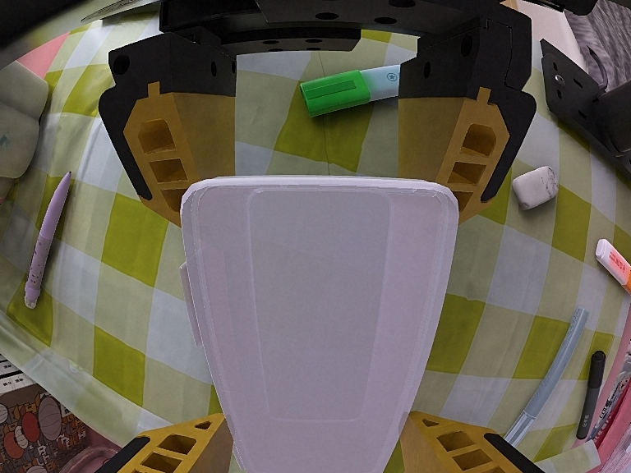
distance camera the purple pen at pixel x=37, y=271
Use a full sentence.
The image puts the purple pen at pixel x=37, y=271 at a depth of 144 mm.

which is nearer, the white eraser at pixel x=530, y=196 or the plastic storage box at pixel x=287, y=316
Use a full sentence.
From the camera's viewpoint, the closer of the white eraser at pixel x=530, y=196 and the plastic storage box at pixel x=287, y=316 is the plastic storage box.

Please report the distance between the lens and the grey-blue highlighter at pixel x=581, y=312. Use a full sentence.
The distance between the lens and the grey-blue highlighter at pixel x=581, y=312 is 149 mm.

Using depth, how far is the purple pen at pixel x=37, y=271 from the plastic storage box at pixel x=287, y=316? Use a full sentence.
The Euclidean distance from the purple pen at pixel x=37, y=271 to the plastic storage box at pixel x=287, y=316 measures 241 mm.

